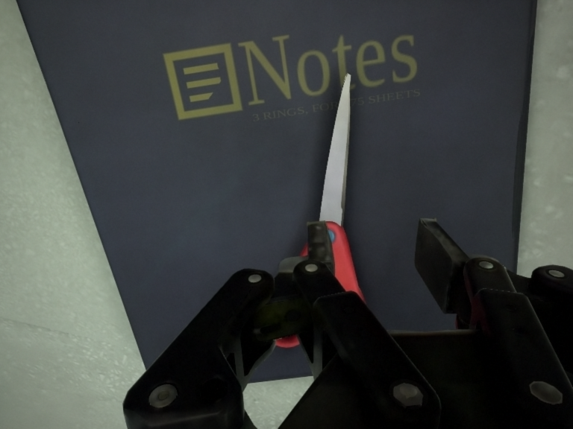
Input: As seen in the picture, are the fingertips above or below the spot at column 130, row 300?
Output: Above
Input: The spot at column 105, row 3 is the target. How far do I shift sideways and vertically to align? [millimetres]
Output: 129 mm to the left, 102 mm up
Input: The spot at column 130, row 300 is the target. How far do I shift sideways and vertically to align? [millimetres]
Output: 143 mm to the left, 74 mm down
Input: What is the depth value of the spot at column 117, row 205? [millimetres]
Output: Approximately 230 mm
